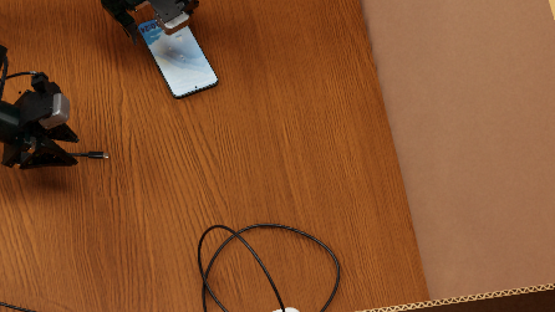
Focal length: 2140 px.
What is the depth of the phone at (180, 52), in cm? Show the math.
Actual span ≈ 7.9 cm
Opposite edges: (155, 66), (198, 43)
Span in the image = √((198 - 155)² + (66 - 43)²) = 49 px
Distance = focal length · actual span / span in the image = 2140 · 7.9 / 49 = 345.0 cm
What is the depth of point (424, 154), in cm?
291.2
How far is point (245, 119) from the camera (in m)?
3.207
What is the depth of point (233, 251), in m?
3.075
